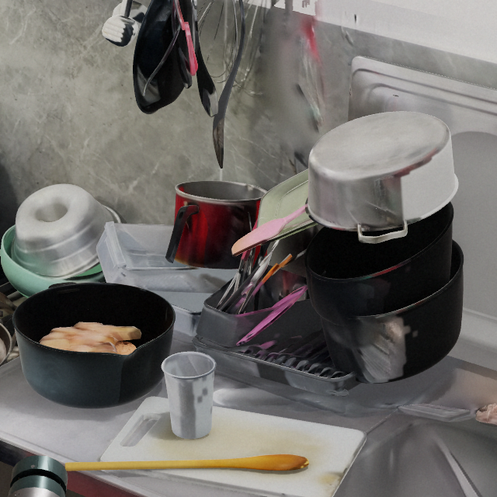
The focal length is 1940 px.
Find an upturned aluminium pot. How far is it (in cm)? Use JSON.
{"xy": [388, 169], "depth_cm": 239.9}
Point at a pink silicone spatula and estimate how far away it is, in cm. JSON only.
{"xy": [240, 248], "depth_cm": 252.4}
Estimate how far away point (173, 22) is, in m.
2.521
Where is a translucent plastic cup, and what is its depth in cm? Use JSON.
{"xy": [187, 394], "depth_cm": 241.4}
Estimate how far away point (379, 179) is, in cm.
239.6
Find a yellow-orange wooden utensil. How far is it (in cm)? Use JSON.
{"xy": [269, 463], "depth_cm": 238.4}
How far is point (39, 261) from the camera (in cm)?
289.3
